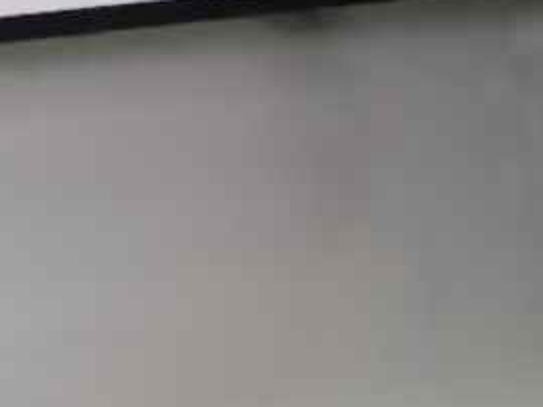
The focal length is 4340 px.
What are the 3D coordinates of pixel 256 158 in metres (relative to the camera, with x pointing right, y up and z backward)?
(-0.004, 0.011, -1.057)

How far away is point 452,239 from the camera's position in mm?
1035

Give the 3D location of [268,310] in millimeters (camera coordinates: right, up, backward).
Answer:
(-1, -25, -1010)

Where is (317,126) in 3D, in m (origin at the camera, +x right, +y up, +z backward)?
(0.011, 0.019, -1.069)

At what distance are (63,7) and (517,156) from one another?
0.120m

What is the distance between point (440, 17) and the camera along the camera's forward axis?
1.109 meters

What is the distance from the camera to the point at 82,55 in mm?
1089

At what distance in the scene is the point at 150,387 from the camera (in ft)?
3.236

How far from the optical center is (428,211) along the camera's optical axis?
1.044m

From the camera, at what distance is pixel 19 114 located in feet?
3.503

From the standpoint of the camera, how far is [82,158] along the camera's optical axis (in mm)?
1054

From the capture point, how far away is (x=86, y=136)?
1.062 meters

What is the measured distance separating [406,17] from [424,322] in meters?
0.125

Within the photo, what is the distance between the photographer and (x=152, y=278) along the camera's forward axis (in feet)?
3.341
